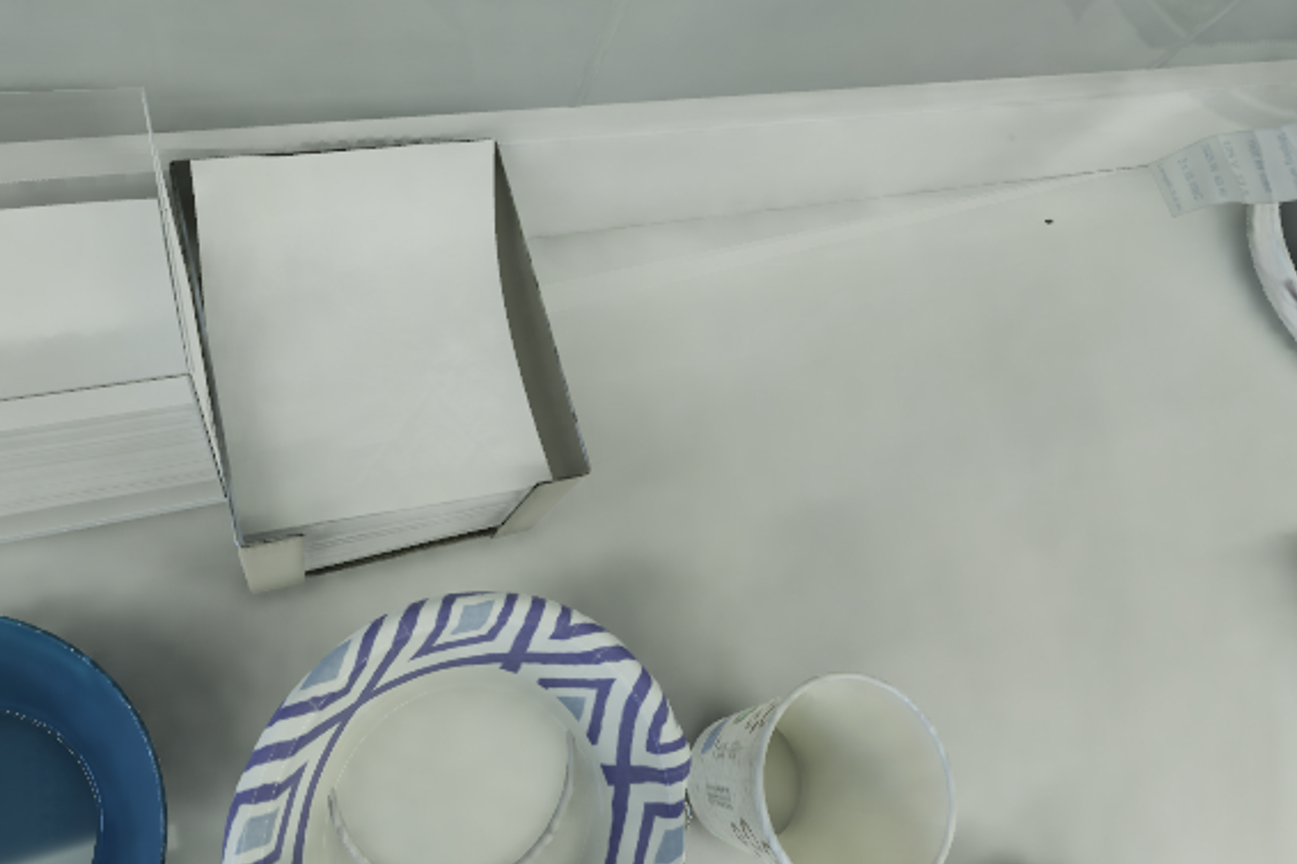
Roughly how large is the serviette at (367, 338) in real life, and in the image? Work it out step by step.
True size ≈ 15.1 cm
Edges: (337, 151), (396, 510)
Size in pixels = sqrt((396 - 337)^2 + (510 - 151)^2) = 364 px
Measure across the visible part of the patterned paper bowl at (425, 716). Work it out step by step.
True size ≈ 14.3 cm
Edges: (247, 760), (691, 760)
Size in pixels = 691 - 247 = 444 px
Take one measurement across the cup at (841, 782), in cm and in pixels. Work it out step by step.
True size ≈ 10.3 cm
Edges: (731, 715), (948, 848)
Size in pixels = sqrt((948 - 731)^2 + (848 - 715)^2) = 255 px
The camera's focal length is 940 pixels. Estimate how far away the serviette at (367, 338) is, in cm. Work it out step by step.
Depth = focal length * true size / size in pixels = 940 * 15.1 / 364 = 39.0 cm
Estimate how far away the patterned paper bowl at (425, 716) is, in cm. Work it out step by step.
Depth = focal length * true size / size in pixels = 940 * 14.3 / 444 = 30.3 cm
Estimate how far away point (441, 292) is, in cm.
41.9
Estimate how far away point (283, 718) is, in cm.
28.9
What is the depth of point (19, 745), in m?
0.389
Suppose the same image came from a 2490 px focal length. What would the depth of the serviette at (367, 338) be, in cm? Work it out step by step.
Depth = focal length * true size / size in pixels = 2490 * 15.1 / 364 = 103.3 cm
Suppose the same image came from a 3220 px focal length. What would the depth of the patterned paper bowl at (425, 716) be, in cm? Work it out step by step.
Depth = focal length * true size / size in pixels = 3220 * 14.3 / 444 = 103.7 cm
